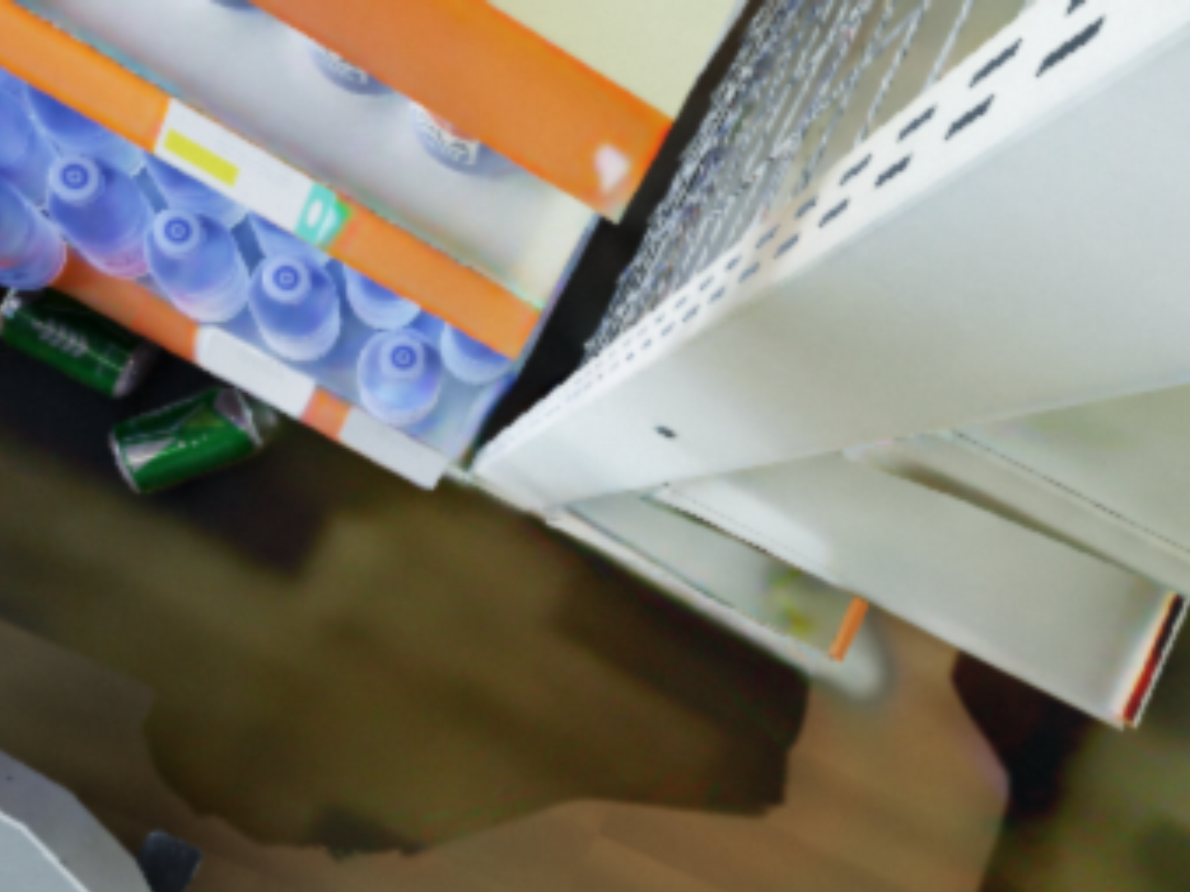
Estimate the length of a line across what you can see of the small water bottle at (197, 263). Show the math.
Real size ~ 5.9 cm
Edge pixels: (159, 283), (236, 244)
Apparent size = sqrt((236 - 159)**2 + (283 - 244)**2) = 86 px
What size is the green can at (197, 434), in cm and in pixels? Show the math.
Real size ~ 11.1 cm
Edge pixels: (119, 463), (251, 415)
Apparent size = sqrt((251 - 119)**2 + (463 - 415)**2) = 140 px
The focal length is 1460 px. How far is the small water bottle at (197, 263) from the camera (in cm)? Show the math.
Distance = focal length * real size / apparent size = 1460 * 5.9 / 86 = 100.2 cm
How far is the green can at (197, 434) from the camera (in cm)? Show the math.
Distance = focal length * real size / apparent size = 1460 * 11.1 / 140 = 115.8 cm
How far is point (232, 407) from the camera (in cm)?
122.8
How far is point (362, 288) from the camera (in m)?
1.053
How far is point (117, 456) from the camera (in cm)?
120.5
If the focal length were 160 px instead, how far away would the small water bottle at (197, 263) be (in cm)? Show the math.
Distance = focal length * real size / apparent size = 160 * 5.9 / 86 = 11.0 cm
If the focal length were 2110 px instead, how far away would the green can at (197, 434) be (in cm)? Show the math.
Distance = focal length * real size / apparent size = 2110 * 11.1 / 140 = 167.3 cm
